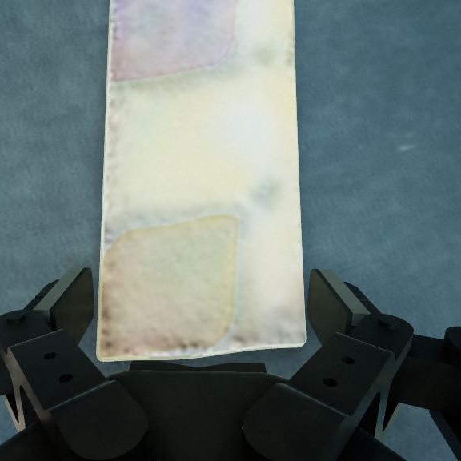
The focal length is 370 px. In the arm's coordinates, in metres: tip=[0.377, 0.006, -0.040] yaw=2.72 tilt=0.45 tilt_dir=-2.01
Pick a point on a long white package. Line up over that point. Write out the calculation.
Long white package: at (204, 65)
Going straight down, the gripper lands at: (199, 285)
Offset right in the image ~ 0.002 m
Offset up in the image ~ 0.094 m
Image right, in the arm's axes = (cos(yaw), sin(yaw)) = (cos(2.72), sin(2.72)) = (-0.912, 0.409)
Image up, in the arm's axes = (-sin(yaw), cos(yaw)) = (-0.409, -0.912)
Move = offset right * image right + offset up * image up = 0.002 * (-0.912, 0.409) + 0.094 * (-0.409, -0.912) = (-0.040, -0.085) m
New position = tip + move = (0.377, 0.006) + (-0.040, -0.085) = (0.337, -0.079) m
Length of the move = sqrt((-0.040)**2 + (-0.085)**2) = 0.094 m
Already lined up (within 0.02 m)? 0.094 >= 0.02, so no
